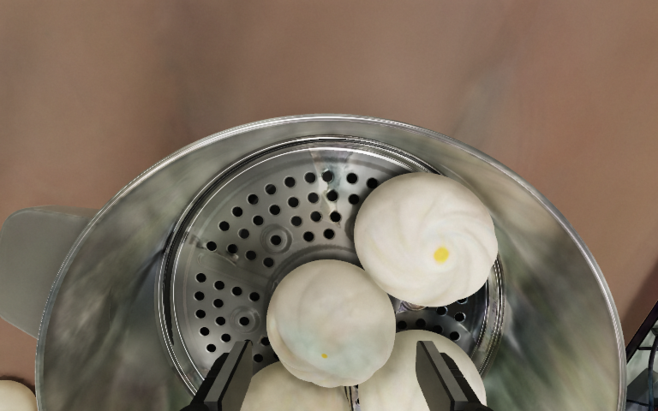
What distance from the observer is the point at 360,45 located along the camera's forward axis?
28.1 centimetres

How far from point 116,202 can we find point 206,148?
1.45 inches

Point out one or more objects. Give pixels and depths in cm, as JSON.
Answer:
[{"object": "grey pot", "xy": [183, 224], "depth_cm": 17.3}, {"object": "large white bun", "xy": [420, 259], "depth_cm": 13.2}]

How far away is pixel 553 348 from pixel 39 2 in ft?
1.747

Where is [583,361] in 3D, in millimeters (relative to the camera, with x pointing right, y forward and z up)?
(116, 119, -71)

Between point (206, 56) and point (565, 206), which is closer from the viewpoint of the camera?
point (206, 56)

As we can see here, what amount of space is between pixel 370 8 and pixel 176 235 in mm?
289

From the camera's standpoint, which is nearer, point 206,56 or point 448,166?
point 448,166

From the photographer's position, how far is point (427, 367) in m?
0.119

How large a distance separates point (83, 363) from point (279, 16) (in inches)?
12.67

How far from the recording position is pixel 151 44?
0.927ft

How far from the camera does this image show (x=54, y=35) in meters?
0.282

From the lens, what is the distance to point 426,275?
0.442 ft

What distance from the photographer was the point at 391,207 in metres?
0.139

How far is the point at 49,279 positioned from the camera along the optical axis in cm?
11.3

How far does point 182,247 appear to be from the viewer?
7.20 inches

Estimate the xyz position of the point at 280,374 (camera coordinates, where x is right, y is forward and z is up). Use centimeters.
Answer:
(-3.1, 17.0, -11.0)

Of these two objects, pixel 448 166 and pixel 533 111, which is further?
pixel 533 111
